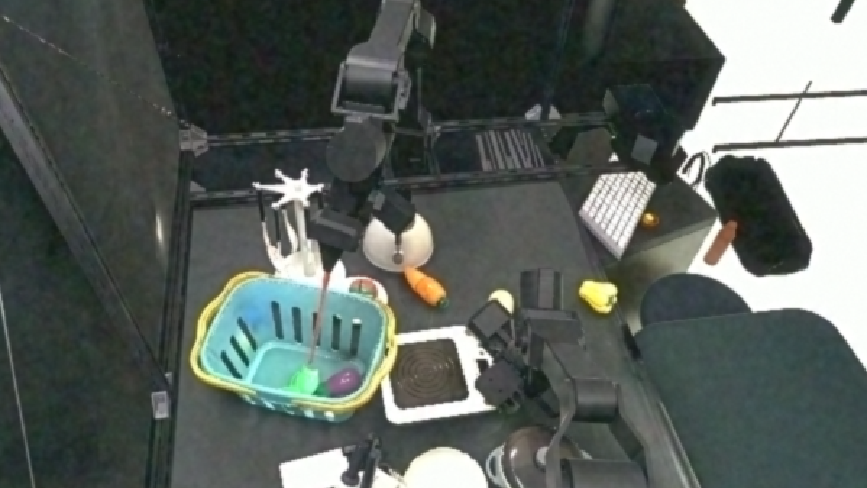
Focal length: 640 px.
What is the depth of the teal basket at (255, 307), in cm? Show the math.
True span ≈ 27.6 cm
Edges: (198, 326), (392, 367)
Apparent span = √((392 - 198)² + (367 - 326)²) = 198 px
Distance = focal length · true span / apparent span = 640 · 27.6 / 198 = 89.2 cm
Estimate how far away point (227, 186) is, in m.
1.25
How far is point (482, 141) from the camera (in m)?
1.38
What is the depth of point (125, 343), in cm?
81.4
